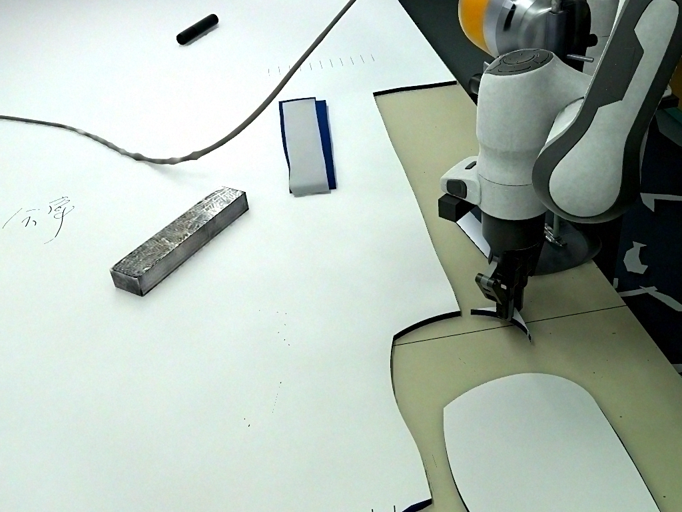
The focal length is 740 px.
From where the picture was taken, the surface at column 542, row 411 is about 848 mm away.
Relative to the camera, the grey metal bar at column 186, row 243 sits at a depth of 1149 mm.
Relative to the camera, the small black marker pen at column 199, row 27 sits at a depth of 2025 mm.
